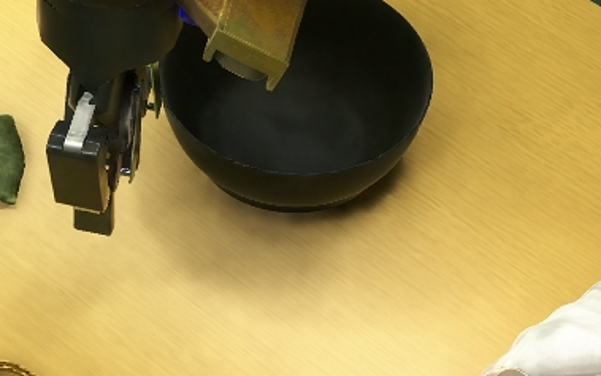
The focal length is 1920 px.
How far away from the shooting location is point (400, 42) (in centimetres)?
121.7

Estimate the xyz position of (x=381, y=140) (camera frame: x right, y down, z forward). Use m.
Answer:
(0.051, -0.030, 1.213)

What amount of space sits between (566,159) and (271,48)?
1.267ft

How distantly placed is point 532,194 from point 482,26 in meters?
0.149

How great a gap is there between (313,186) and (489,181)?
0.459 feet

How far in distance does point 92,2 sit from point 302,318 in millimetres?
293

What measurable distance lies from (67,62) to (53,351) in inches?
8.85

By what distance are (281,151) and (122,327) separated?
0.166m

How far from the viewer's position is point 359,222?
3.896 feet

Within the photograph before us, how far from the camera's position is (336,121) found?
1.232 meters

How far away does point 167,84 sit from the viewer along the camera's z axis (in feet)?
3.908

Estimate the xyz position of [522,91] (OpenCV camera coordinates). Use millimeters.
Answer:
(147, -64, 1268)

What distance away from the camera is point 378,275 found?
1.162 meters

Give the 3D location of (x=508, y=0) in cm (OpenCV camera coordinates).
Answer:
(14.3, -12.9, 132.2)

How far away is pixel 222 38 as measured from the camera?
0.892m

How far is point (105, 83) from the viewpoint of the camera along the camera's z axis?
95.7cm

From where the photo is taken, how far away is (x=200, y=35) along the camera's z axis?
4.017 ft

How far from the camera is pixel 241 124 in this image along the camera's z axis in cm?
122.6
